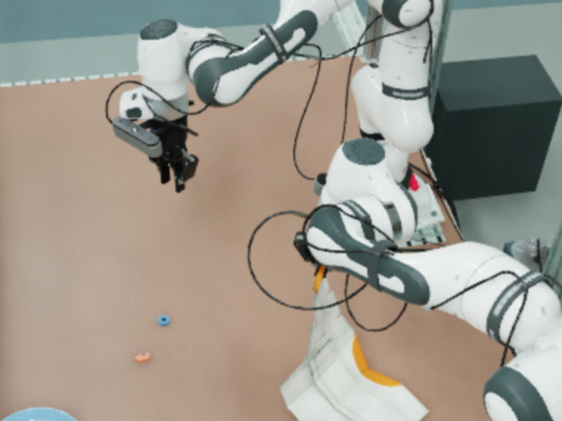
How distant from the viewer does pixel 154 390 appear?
1983mm

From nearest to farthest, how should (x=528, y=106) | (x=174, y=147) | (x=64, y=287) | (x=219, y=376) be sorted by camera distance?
(x=174, y=147) < (x=219, y=376) < (x=64, y=287) < (x=528, y=106)

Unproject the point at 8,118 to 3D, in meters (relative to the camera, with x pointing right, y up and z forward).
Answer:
(-0.727, 0.245, 2.587)

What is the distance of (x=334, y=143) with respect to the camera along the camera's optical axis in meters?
2.556

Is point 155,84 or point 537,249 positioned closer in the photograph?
point 155,84

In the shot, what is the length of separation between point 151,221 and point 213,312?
0.327 meters

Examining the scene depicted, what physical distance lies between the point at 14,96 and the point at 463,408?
150.1 centimetres

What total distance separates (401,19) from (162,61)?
0.460 m

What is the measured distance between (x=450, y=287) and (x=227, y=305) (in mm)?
937

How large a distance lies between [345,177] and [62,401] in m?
0.852

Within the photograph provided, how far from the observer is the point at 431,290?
4.292ft

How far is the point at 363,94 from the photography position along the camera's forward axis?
211.5 cm

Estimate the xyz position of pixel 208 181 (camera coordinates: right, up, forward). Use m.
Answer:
(-0.184, 0.073, 2.436)

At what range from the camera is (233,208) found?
2371 mm

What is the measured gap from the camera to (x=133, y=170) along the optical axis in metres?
2.459

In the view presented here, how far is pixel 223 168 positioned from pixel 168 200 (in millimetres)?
180

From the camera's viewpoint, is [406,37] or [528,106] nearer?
[406,37]

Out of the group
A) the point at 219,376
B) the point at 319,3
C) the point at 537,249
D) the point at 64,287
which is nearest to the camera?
the point at 319,3

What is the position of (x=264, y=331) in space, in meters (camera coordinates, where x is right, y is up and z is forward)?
(-0.036, -0.270, 2.099)

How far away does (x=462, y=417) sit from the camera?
1.949 m

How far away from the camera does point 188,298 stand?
2162mm

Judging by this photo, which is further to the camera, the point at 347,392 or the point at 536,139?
the point at 536,139

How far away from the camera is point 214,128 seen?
258.4 cm
